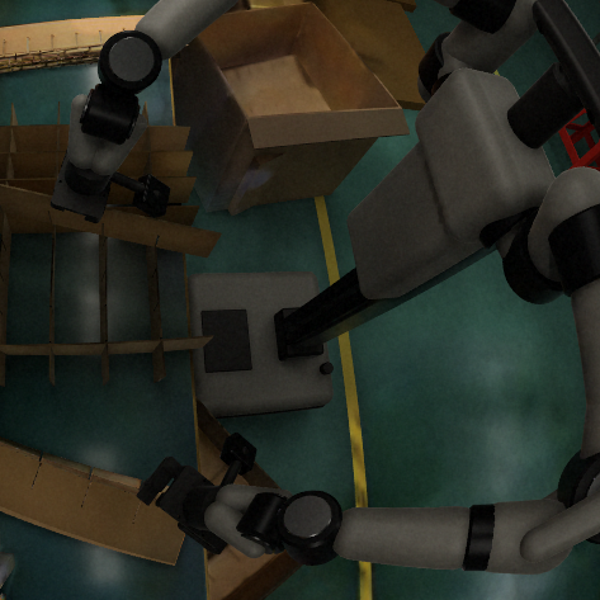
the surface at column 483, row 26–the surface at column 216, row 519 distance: 64.1 cm
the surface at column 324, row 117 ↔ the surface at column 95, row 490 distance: 118.1 cm
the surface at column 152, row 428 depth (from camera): 76.0 cm
